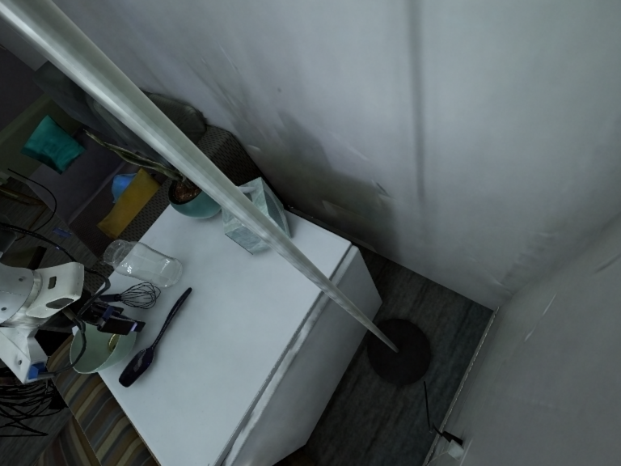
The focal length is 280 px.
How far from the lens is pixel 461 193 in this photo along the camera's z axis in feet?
1.931

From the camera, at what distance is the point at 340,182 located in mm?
904

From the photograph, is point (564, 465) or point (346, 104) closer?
point (564, 465)

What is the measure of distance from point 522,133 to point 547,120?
0.035 metres

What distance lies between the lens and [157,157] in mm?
1341

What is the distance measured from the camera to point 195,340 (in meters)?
0.687

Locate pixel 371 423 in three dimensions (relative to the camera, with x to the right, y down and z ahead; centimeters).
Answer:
(23.8, 72.2, 106.2)

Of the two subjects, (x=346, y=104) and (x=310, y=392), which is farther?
(x=310, y=392)

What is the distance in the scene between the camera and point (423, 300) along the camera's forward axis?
46.63 inches

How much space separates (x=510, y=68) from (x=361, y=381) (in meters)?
1.134

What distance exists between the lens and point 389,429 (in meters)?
1.035

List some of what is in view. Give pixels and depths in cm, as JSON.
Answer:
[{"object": "potted plant", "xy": [196, 197], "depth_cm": 75.0}, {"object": "floor lamp", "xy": [89, 68], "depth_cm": 11.1}, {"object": "clear container", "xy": [154, 264], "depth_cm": 70.8}, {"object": "black whisk", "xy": [107, 297], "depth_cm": 80.3}, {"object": "teal cushion", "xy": [60, 146], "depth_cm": 170.0}, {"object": "black spoon", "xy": [137, 366], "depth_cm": 70.0}]

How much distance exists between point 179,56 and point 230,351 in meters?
0.810

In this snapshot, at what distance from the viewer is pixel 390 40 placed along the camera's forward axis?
1.297ft

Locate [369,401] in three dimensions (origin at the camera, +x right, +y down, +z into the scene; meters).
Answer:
(0.235, 0.659, 1.095)

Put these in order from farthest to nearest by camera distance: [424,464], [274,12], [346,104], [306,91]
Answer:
[424,464]
[306,91]
[346,104]
[274,12]

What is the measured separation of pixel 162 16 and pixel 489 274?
3.664 ft

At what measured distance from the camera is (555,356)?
372mm
